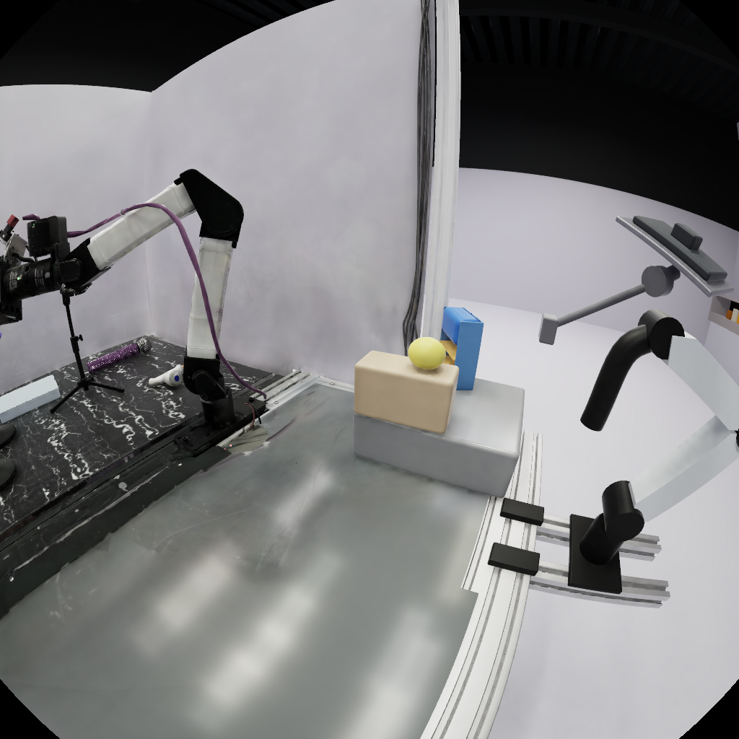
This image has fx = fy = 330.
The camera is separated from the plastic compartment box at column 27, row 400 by 52 cm.
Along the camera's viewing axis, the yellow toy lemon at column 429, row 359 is 43 cm out.
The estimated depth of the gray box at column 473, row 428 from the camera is 47 cm.
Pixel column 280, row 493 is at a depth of 44 cm.
